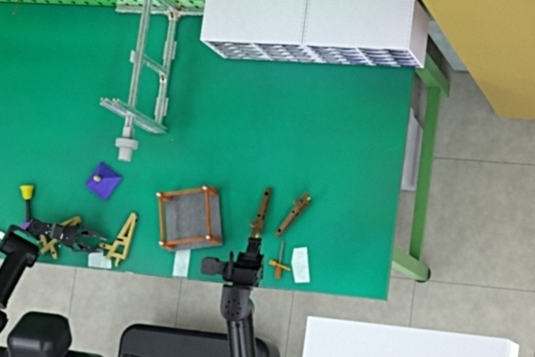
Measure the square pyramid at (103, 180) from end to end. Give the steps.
Actual size ≈ 9.6 cm
Endpoints: (94, 193), (111, 169)
Size in the image = √((111 - 94)² + (193 - 169)²) = 29 px
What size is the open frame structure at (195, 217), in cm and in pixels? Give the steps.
Actual size ≈ 19.3 cm
Endpoints: (160, 220), (221, 216)
Size in the image = √((221 - 160)² + (220 - 216)²) = 61 px
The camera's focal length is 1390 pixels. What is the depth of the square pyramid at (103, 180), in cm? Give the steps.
Depth = focal length × actual size / size in the image = 1390 × 9.6 / 29 = 460.1 cm
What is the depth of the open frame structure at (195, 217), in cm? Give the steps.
Depth = focal length × actual size / size in the image = 1390 × 19.3 / 61 = 439.8 cm
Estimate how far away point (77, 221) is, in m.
4.55
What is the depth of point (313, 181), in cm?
432.7
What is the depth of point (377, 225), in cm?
423.5
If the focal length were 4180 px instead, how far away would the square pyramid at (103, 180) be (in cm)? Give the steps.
Depth = focal length × actual size / size in the image = 4180 × 9.6 / 29 = 1383.7 cm
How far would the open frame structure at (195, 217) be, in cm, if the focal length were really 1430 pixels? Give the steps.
Depth = focal length × actual size / size in the image = 1430 × 19.3 / 61 = 452.4 cm
